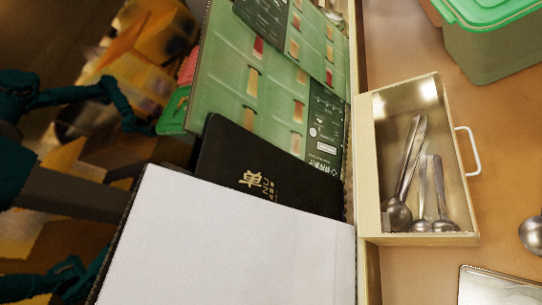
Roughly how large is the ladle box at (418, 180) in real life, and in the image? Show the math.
Real size ~ 37.7 cm
Endpoints: (415, 76), (420, 245)
Size in pixels = sqrt((420 - 415)**2 + (245 - 76)**2) = 169 px
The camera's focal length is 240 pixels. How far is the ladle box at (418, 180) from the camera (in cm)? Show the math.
Depth = focal length * real size / size in pixels = 240 * 37.7 / 169 = 53.5 cm
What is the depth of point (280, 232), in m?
0.412
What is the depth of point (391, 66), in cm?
80.1
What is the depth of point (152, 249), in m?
0.277
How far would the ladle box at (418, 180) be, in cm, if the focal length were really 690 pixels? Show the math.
Depth = focal length * real size / size in pixels = 690 * 37.7 / 169 = 153.9 cm
